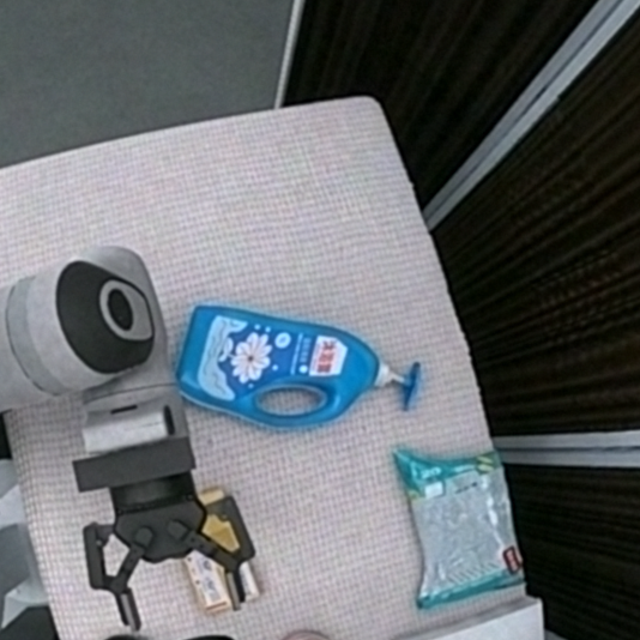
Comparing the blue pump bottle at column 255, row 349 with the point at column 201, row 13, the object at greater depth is the point at column 201, row 13.
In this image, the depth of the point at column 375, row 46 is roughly 930 mm.
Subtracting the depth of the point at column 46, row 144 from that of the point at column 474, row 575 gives -728 mm.
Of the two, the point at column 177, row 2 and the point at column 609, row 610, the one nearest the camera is the point at column 609, row 610.
